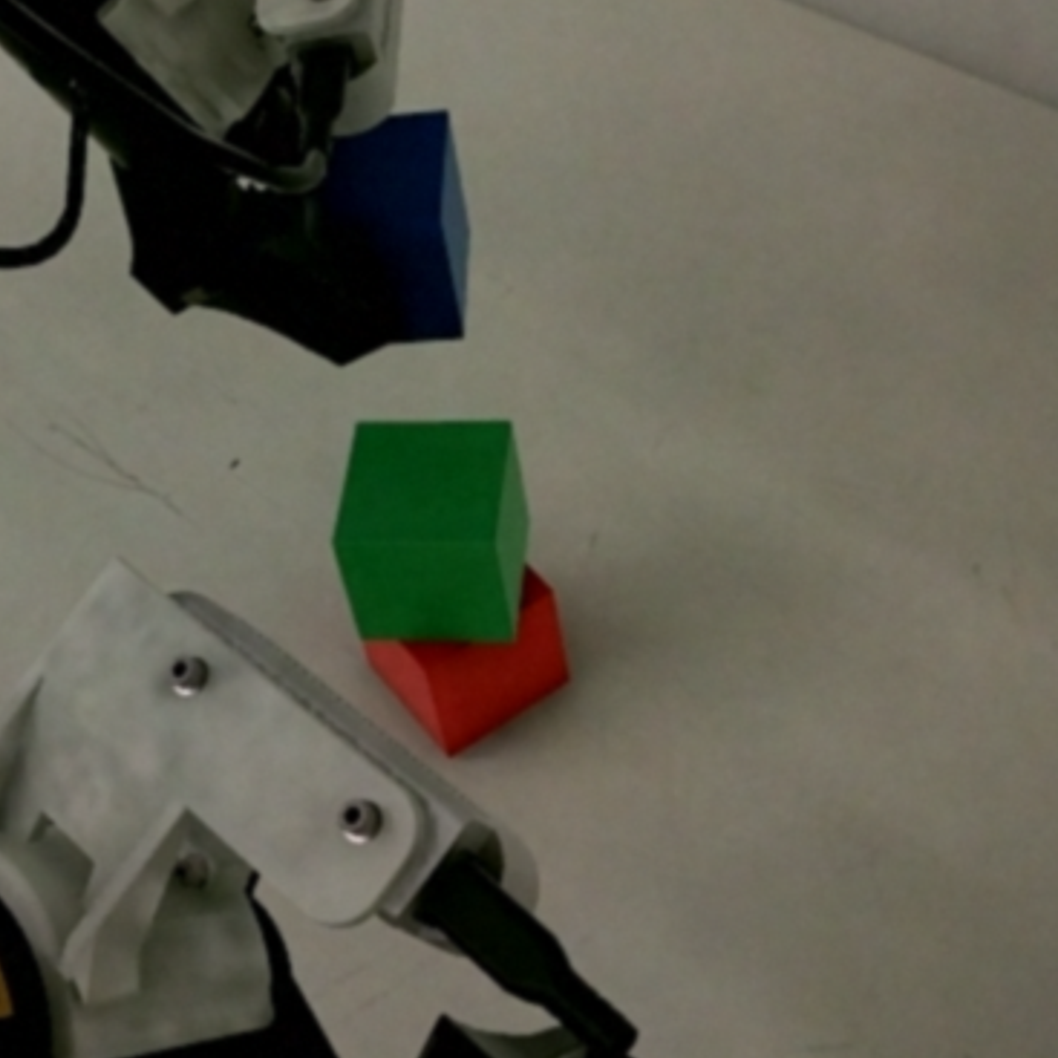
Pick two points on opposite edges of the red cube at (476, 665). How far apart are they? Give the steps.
Physical span ≈ 6.0 cm
Edges: (401, 702), (559, 626)
Span in the image = √((559 − 401)² + (702 − 626)²) = 175 px
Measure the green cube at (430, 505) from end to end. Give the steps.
Physical span ≈ 6.9 cm
Edges: (430, 420), (430, 639)
Span in the image = 639 − 420 = 219 px
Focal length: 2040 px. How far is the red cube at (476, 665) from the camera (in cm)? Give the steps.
Depth = focal length × physical span / span in the image = 2040 × 6.0 / 175 = 69.9 cm
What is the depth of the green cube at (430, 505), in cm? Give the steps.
Depth = focal length × physical span / span in the image = 2040 × 6.9 / 219 = 64.3 cm
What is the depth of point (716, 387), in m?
0.76
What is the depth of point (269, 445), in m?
0.79
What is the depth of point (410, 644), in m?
0.65
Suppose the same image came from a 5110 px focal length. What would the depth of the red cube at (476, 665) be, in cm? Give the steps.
Depth = focal length × physical span / span in the image = 5110 × 6.0 / 175 = 175.2 cm
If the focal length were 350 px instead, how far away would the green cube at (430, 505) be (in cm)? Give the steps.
Depth = focal length × physical span / span in the image = 350 × 6.9 / 219 = 11.0 cm
